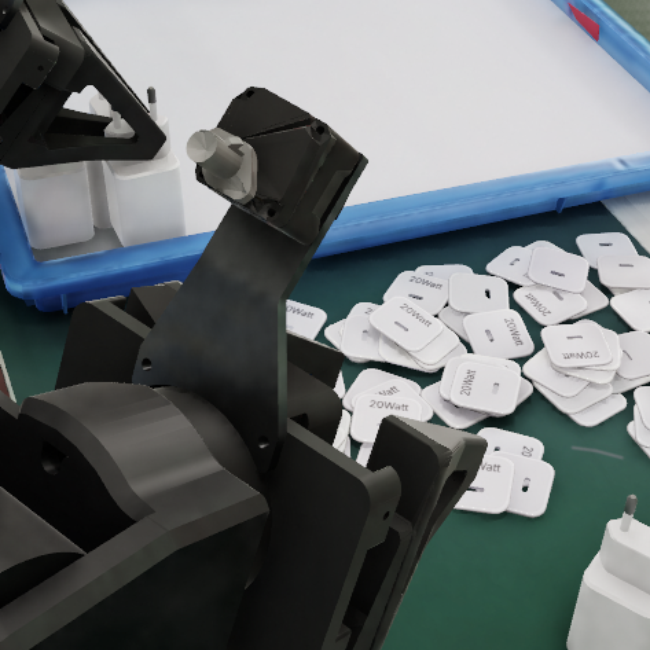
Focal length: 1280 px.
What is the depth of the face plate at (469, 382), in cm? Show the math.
Actual span ≈ 3.2 cm
Edges: (452, 381), (517, 395)
Apparent span = √((517 - 452)² + (395 - 381)²) = 66 px
Distance = focal length · actual span / apparent span = 1280 · 3.2 / 66 = 62.1 cm
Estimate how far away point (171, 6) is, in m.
0.866
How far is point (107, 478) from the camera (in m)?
0.266
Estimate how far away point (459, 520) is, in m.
0.552
